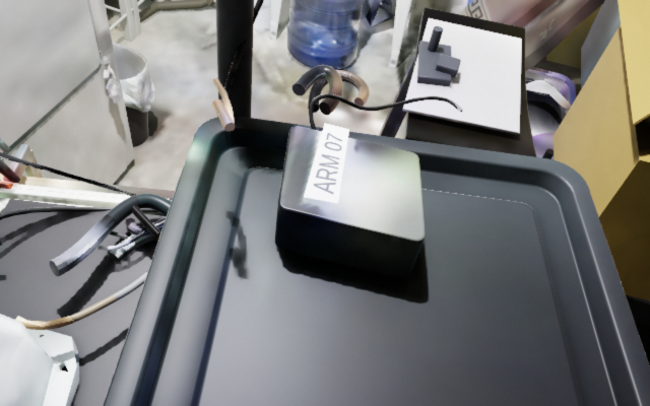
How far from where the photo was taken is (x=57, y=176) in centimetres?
138.0

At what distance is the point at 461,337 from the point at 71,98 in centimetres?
119.7

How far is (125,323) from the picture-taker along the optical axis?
52.9 centimetres

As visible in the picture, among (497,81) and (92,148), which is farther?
(92,148)

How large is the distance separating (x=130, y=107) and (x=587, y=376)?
1.493m

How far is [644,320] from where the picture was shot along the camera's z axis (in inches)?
43.51

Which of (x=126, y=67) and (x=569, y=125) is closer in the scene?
(x=569, y=125)

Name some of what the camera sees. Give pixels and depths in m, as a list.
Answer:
- curved tube [362,99]: 0.717 m
- black box [366,188]: 0.461 m
- dark grey block [438,58]: 1.049 m

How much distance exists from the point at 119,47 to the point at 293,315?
4.876ft

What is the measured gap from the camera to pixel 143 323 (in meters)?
0.402

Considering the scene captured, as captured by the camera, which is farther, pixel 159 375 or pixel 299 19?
pixel 299 19

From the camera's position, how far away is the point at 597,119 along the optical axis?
1.140 m

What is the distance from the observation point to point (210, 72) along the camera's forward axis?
2098 mm

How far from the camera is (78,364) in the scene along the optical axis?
1.617 ft

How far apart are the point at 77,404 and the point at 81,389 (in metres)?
0.013

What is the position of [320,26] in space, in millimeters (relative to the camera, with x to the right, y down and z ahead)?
(-17, -640, 2045)

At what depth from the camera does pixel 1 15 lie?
1052 millimetres

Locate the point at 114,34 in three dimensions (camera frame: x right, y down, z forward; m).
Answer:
(-0.819, -0.657, 2.187)
